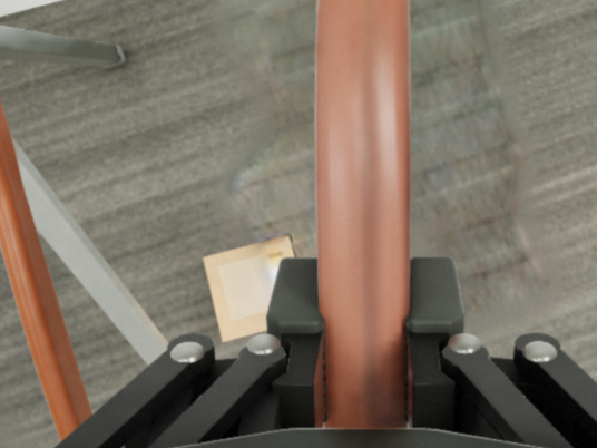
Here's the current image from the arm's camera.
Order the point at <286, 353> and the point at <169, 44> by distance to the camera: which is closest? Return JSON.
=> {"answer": "point at <286, 353>"}
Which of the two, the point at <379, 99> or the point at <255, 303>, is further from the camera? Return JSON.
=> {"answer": "point at <255, 303>"}
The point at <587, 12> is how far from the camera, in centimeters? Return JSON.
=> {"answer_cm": 143.4}
